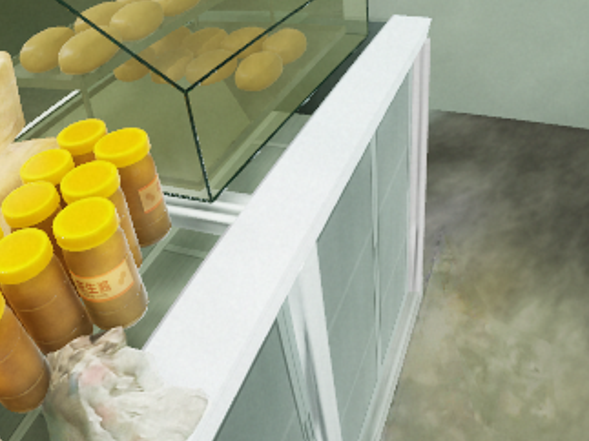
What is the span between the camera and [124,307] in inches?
19.47

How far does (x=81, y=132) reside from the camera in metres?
0.590

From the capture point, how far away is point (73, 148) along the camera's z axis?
57.2cm

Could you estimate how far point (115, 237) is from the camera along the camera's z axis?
1.543 feet

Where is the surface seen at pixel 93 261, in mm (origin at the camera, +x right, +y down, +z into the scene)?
(-170, 36, 457)

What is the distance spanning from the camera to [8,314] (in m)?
0.411

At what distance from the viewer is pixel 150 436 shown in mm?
405

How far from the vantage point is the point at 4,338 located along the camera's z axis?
0.398m

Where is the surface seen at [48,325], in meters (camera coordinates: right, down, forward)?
(-0.215, 0.091, 0.455)

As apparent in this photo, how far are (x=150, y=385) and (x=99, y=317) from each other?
90mm

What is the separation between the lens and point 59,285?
1.487ft

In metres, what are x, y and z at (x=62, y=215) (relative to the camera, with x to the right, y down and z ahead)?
(-0.203, -0.002, 0.468)

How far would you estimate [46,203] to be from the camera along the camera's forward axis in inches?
19.17
